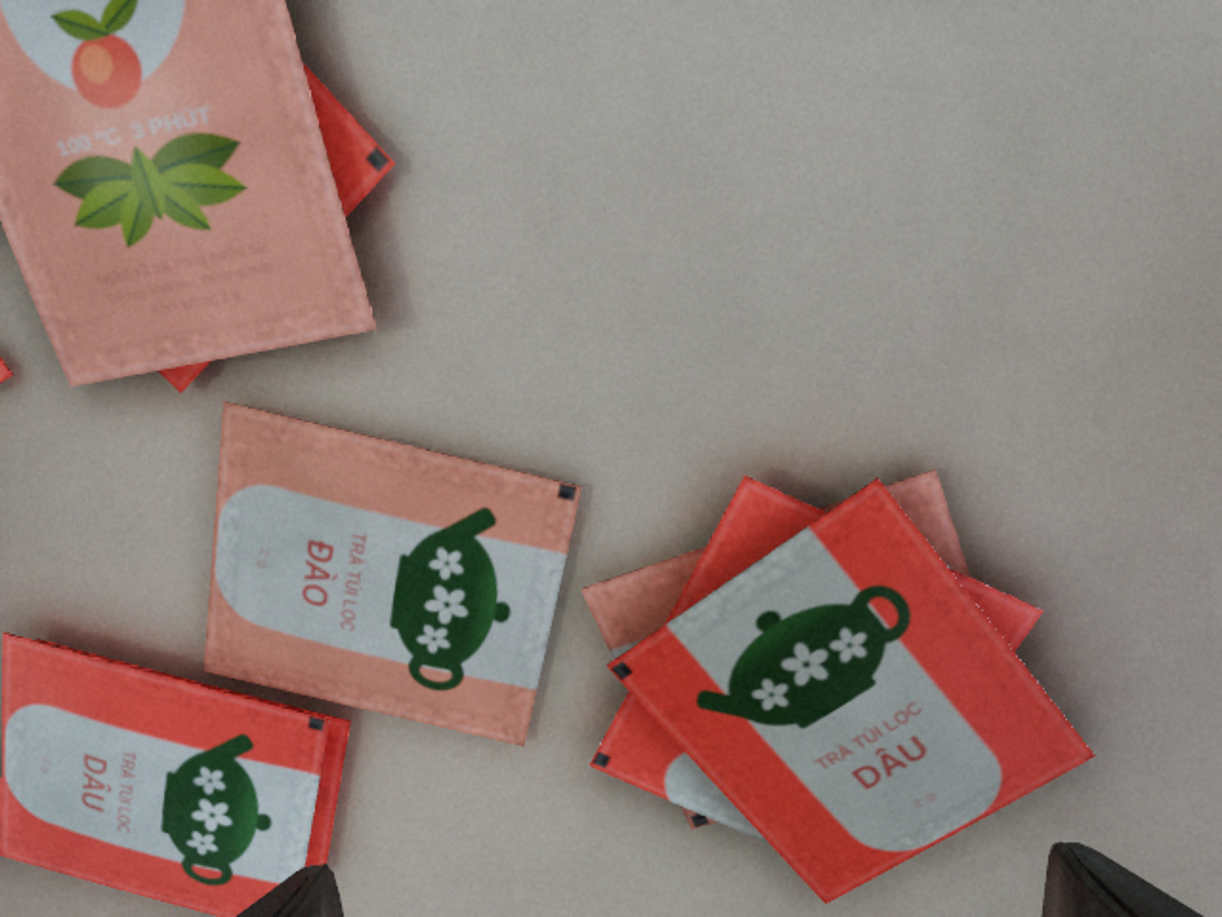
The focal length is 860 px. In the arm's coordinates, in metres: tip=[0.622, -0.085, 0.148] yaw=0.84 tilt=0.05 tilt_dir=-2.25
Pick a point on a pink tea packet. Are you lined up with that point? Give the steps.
Pink tea packet: at (371, 528)
Spot straight below the gripper: (682, 547)
Error right in the picture ≈ -0.065 m
Error up in the picture ≈ 0.009 m
Picture right, in the arm's axes = (cos(yaw), sin(yaw)) = (cos(0.84), sin(0.84)) = (0.667, 0.745)
Picture up, in the arm's axes = (-sin(yaw), cos(yaw)) = (-0.745, 0.667)
Move = error right · picture right + error up · picture up = -0.065 · (0.667, 0.745) + 0.009 · (-0.745, 0.667) = (-0.050, -0.042) m
Target = tip + move = (0.622, -0.085) + (-0.050, -0.042) = (0.572, -0.127) m
Distance to move = √((-0.050)² + (-0.042)²) = 0.065 m
Lined up (within 0.02 m)? 0.065 ≥ 0.02, so no
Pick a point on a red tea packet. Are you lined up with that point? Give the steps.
Red tea packet: at (226, 763)
Spot straight below the gripper: (682, 547)
Error right in the picture ≈ -0.106 m
Error up in the picture ≈ -0.045 m
Picture right, in the arm's axes = (cos(yaw), sin(yaw)) = (cos(0.84), sin(0.84)) = (0.667, 0.745)
Picture up, in the arm's axes = (-sin(yaw), cos(yaw)) = (-0.745, 0.667)
Move = error right · picture right + error up · picture up = -0.106 · (0.667, 0.745) + (-0.045) · (-0.745, 0.667) = (-0.037, -0.109) m
Target = tip + move = (0.622, -0.085) + (-0.037, -0.109) = (0.585, -0.194) m
Distance to move = √((-0.037)² + (-0.109)²) = 0.115 m
Lined up (within 0.02 m)? 0.115 ≥ 0.02, so no
